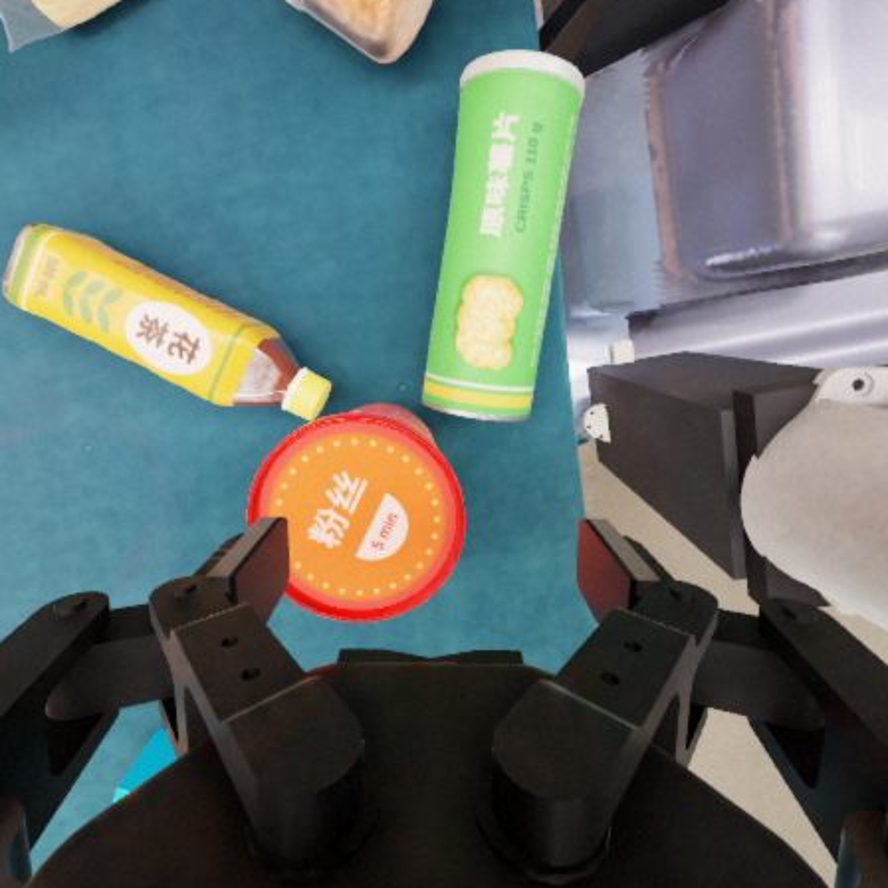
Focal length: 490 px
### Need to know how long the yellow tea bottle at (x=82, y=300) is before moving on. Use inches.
7.5 inches

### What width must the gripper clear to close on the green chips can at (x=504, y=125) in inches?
2.7 inches

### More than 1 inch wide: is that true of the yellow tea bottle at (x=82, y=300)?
Yes

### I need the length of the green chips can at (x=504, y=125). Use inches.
7.6 inches

